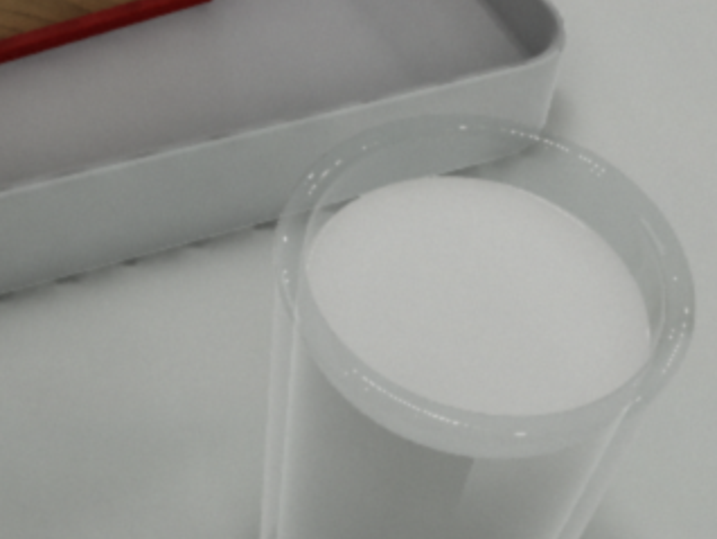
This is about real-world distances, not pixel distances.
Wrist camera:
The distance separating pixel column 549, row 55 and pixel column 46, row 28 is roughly 12.0 centimeters.
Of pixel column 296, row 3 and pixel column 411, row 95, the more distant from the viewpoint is pixel column 296, row 3.
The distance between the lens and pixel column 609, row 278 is 19.0 centimeters.
